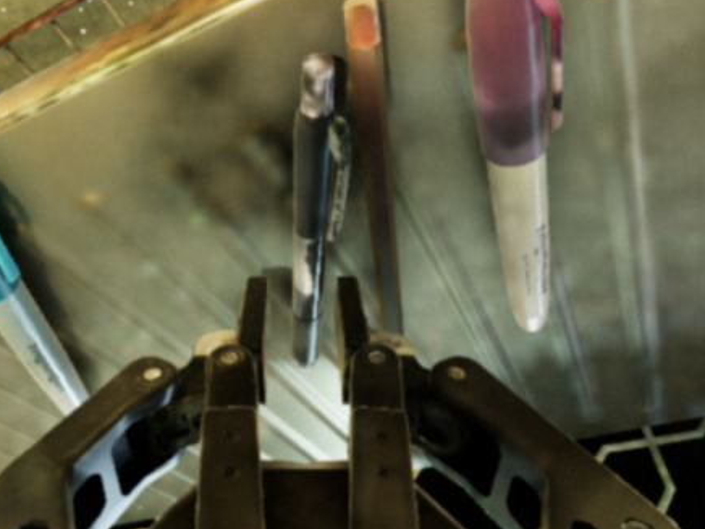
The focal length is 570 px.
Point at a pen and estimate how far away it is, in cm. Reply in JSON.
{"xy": [317, 133], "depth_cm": 13.8}
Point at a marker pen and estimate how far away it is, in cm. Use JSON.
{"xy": [526, 225], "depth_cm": 15.8}
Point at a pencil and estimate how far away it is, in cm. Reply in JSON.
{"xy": [377, 130], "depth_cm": 14.3}
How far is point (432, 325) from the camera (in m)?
0.22
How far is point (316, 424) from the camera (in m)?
0.29
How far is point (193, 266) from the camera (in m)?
0.19
